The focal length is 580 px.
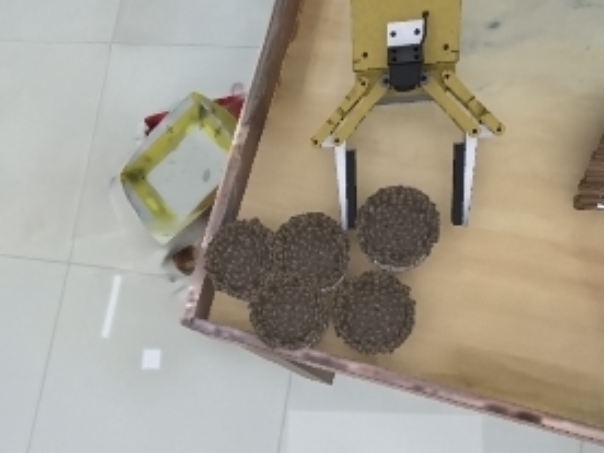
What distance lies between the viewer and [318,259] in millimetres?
522

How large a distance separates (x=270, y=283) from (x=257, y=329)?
4.3 centimetres

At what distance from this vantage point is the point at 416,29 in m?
0.484

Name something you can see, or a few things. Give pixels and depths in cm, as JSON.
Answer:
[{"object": "brown bristle bundles", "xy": [305, 322], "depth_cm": 50.7}]

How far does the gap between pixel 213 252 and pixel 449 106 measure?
0.779ft

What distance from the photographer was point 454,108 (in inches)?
19.58

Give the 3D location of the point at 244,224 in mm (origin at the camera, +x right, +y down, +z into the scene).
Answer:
(-55, 2, 546)

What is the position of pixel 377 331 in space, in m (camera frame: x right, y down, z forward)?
(0.065, 0.092, 0.492)

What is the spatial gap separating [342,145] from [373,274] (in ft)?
0.373

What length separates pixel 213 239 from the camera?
21.42 inches

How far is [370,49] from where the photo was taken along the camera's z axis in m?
0.496

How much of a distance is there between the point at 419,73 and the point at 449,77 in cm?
4.1

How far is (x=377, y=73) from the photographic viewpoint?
1.661 ft

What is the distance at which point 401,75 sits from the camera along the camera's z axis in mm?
468

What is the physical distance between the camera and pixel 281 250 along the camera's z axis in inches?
20.98

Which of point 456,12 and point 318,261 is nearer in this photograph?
point 456,12
